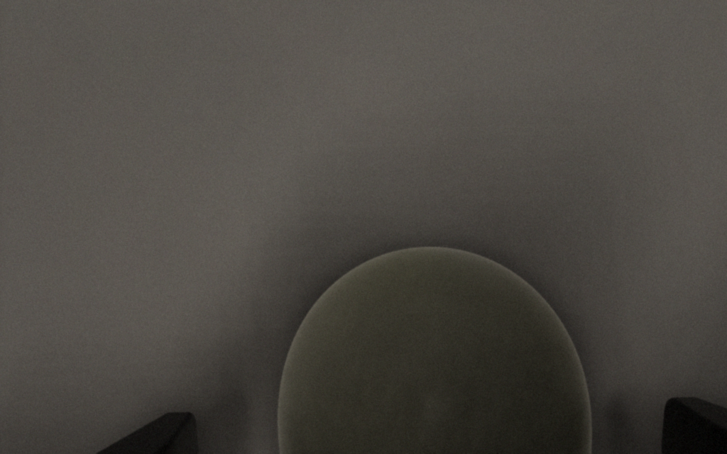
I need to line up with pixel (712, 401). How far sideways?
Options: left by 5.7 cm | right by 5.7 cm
right by 5.7 cm

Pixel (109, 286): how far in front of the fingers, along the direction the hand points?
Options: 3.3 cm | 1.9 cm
3.3 cm

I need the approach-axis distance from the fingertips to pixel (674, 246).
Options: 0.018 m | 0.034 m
0.034 m

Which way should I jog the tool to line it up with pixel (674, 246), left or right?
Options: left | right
right

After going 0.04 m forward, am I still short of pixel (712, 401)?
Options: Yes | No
No

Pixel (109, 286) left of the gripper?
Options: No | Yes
Yes

